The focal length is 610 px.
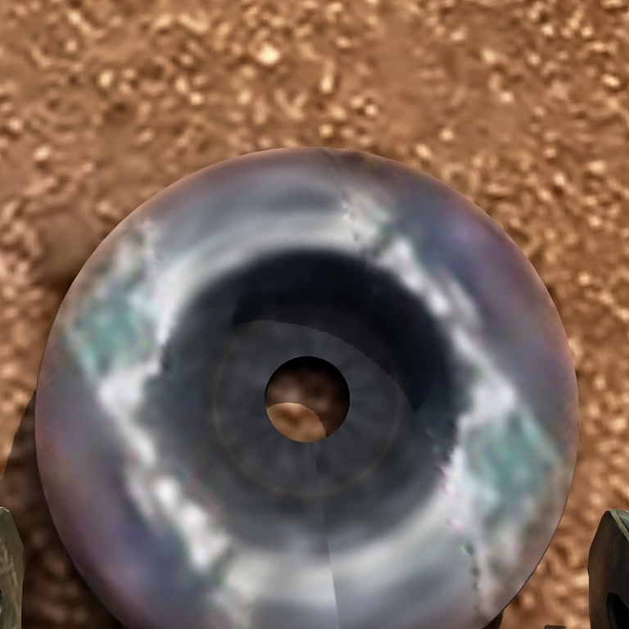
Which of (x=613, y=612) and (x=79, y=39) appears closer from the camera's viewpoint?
(x=613, y=612)

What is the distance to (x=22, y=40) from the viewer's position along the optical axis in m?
0.133

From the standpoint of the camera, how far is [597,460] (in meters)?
0.115

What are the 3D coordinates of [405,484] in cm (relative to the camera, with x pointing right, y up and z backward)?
(1.6, -3.0, -10.6)

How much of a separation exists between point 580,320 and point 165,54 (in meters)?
0.103

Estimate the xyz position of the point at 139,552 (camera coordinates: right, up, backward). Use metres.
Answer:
(-0.029, -0.039, -0.100)

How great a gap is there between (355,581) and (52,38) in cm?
12.7

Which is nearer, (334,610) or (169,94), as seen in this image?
(334,610)

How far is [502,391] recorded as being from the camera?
0.348 feet

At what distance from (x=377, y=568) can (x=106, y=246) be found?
0.242 feet

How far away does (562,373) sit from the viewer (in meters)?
0.107

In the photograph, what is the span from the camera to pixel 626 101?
0.130 m

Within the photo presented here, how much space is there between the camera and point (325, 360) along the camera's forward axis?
11.4cm

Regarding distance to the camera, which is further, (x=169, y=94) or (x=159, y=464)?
(x=169, y=94)

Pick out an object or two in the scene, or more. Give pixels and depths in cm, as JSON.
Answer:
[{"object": "small grinding disc", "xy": [446, 437], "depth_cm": 10.6}]

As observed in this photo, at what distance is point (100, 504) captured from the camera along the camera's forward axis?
0.102 m

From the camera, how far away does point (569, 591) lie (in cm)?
11.0

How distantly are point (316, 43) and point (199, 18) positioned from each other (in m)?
0.027
